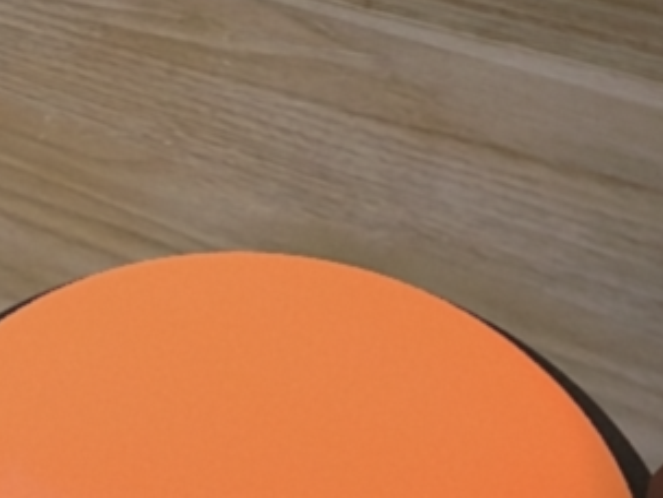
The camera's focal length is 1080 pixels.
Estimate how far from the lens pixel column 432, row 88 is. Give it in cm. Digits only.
29.6
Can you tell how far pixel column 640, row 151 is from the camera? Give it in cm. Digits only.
27.9
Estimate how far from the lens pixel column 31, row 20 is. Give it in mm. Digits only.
315
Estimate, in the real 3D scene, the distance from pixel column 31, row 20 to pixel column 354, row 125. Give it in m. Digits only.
0.107
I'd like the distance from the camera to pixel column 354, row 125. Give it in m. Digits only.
0.282
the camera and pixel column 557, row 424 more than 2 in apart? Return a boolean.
true
